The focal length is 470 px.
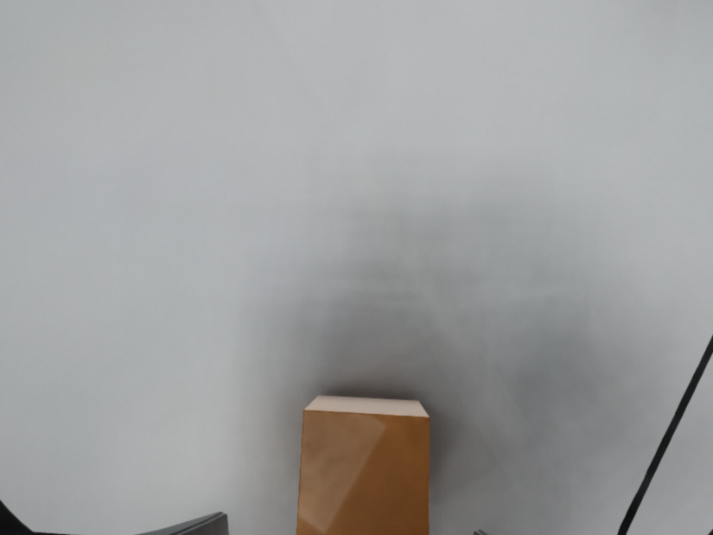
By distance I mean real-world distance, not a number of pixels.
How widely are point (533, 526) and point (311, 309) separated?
0.115 m

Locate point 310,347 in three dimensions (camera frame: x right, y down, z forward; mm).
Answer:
(-19, 32, 195)

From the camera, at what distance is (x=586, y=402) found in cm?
18.8

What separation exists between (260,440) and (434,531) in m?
0.074

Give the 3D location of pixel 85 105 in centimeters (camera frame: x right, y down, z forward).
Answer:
(-12.7, -7.6, 21.5)

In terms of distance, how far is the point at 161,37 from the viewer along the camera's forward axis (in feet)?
0.718

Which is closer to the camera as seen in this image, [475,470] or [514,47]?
[475,470]

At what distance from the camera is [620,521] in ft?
0.596

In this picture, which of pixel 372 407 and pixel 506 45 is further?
pixel 506 45

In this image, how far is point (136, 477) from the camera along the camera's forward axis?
0.624 ft

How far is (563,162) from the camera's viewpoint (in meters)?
0.202

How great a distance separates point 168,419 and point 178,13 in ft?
0.611

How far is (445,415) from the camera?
0.621ft

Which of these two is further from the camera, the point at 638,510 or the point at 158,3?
the point at 158,3

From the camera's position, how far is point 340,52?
0.214 meters

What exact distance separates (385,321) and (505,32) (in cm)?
14.1

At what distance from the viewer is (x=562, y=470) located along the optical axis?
18.5 centimetres

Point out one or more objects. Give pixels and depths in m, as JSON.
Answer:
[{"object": "orange block", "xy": [374, 475], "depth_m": 0.149}]
